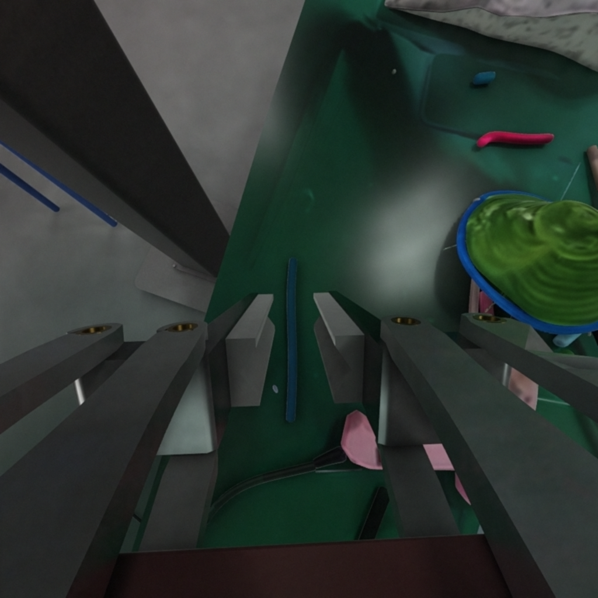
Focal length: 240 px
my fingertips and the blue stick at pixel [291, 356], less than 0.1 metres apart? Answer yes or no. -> yes
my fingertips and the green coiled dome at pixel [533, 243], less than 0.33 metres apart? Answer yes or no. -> yes
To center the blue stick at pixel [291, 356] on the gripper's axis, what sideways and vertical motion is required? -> 0.001 metres to the left / 0.043 metres down
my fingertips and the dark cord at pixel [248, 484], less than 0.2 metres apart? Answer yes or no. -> yes
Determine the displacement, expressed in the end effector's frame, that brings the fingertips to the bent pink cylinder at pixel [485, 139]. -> 0.162 metres to the right / 0.121 metres up / 0.103 metres forward
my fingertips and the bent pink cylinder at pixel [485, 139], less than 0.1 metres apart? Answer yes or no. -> no
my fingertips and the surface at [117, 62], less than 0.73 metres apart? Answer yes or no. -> yes
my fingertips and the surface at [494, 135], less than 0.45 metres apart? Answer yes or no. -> yes
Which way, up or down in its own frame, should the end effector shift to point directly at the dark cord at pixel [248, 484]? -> down
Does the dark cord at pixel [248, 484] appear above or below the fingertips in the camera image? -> below
